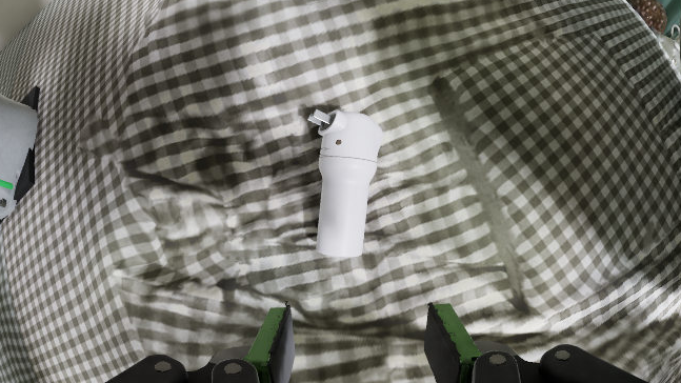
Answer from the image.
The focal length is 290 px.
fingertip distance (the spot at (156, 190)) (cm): 19.1
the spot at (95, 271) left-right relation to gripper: left
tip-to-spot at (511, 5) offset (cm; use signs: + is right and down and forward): 17.7, -23.7, 15.7
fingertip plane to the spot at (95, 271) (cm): 6.5
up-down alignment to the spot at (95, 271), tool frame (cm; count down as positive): 3.0
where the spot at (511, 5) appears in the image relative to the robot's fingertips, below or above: above
